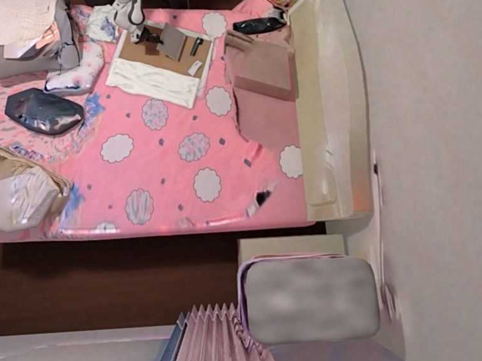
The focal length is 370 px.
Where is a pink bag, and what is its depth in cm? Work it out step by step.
Location: (266, 63)
Edges: (224, 56), (289, 74)
Apparent size = √((289 − 224)² + (74 − 56)²) = 67 px
Physical size ≈ 45.6 cm
Distance from the camera = focal length × physical size ÷ apparent size = 370 × 45.6 ÷ 67 = 251.8 cm
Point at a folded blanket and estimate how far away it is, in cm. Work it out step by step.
Location: (6, 213)
Edges: (6, 178), (24, 229)
Apparent size = √((24 − 6)² + (229 − 178)²) = 54 px
Physical size ≈ 31.3 cm
Distance from the camera = focal length × physical size ÷ apparent size = 370 × 31.3 ÷ 54 = 214.5 cm
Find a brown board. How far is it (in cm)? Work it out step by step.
Location: (148, 51)
Edges: (117, 44), (208, 67)
Apparent size = √((208 − 117)² + (67 − 44)²) = 94 px
Physical size ≈ 64.7 cm
Distance from the camera = focal length × physical size ÷ apparent size = 370 × 64.7 ÷ 94 = 254.7 cm
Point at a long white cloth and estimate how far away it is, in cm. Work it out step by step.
Location: (142, 85)
Edges: (110, 71), (196, 94)
Apparent size = √((196 − 110)² + (94 − 71)²) = 89 px
Physical size ≈ 60.1 cm
Distance from the camera = focal length × physical size ÷ apparent size = 370 × 60.1 ÷ 89 = 249.9 cm
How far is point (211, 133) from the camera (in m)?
2.423
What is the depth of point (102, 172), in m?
2.316
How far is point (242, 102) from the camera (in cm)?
248.1
